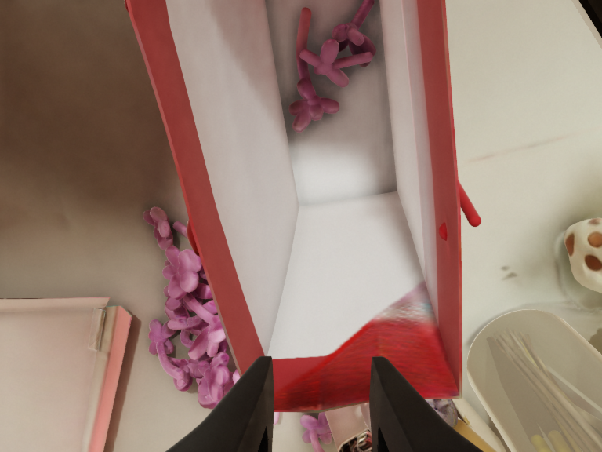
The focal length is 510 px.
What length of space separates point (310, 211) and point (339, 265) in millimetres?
95

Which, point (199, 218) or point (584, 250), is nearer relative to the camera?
point (199, 218)

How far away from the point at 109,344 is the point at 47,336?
4.6 centimetres

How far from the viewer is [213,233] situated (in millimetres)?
167

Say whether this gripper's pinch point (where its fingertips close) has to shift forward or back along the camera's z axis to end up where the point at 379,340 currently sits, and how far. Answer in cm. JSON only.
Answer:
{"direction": "forward", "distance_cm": 8.5}

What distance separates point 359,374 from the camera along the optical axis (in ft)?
0.597

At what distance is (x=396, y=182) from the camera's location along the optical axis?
37.4 cm

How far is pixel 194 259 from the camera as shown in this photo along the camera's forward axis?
336 mm

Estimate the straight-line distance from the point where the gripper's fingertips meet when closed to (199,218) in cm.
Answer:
6.5

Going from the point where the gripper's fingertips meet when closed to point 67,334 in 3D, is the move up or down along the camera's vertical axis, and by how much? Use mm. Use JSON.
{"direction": "down", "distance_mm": 47}

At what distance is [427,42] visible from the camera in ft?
0.500

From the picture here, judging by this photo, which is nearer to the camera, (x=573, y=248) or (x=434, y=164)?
(x=434, y=164)

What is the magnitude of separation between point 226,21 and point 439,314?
6.30 inches

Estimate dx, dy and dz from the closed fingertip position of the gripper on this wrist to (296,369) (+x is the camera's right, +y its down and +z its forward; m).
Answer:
(-0.006, 0.020, 0.079)

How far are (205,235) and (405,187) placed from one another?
0.171 m

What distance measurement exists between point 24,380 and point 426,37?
370 millimetres

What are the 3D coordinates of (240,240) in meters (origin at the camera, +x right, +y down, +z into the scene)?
(-0.024, 0.006, 0.201)

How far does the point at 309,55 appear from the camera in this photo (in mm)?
323

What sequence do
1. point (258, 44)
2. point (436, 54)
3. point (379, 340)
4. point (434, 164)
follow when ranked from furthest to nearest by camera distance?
point (258, 44), point (379, 340), point (434, 164), point (436, 54)

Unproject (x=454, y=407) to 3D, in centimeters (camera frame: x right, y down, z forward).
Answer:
(10.3, 12.2, 34.2)

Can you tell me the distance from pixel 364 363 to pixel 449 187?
0.075 m

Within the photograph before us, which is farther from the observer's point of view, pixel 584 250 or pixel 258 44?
pixel 584 250

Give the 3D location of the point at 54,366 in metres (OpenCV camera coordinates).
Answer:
(-0.187, 0.106, 0.385)

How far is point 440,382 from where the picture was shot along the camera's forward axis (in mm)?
171

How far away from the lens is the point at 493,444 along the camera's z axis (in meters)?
0.411

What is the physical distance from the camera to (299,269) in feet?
0.895

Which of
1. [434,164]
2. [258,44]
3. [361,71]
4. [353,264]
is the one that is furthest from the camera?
[361,71]
